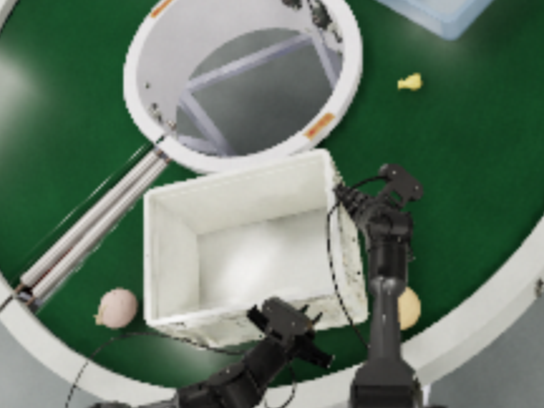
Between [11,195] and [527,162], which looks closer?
[527,162]

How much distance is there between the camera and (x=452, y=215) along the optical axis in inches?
54.80

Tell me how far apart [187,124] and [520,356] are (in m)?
1.589

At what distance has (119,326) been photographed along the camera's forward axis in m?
1.496

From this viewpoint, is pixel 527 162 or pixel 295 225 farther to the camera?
pixel 295 225

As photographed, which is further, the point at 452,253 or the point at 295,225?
the point at 295,225

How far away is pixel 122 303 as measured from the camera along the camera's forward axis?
1478 millimetres

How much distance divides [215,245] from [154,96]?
1.839 feet

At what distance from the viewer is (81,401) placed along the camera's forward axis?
2403 millimetres

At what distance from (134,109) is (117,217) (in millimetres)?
289

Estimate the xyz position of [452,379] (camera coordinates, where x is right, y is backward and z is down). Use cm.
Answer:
(57.1, -201.7, 55.7)

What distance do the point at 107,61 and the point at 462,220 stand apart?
1100 millimetres

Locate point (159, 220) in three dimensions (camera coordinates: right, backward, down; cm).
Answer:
(-23.5, -138.6, 3.8)

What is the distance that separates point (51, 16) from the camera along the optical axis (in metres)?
2.056

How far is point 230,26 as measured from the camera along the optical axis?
201.4cm

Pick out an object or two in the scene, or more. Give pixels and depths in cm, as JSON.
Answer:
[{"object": "white round ring", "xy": [200, 13], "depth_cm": 193.7}]

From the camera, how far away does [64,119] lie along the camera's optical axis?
6.129 ft

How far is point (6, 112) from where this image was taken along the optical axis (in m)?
1.954
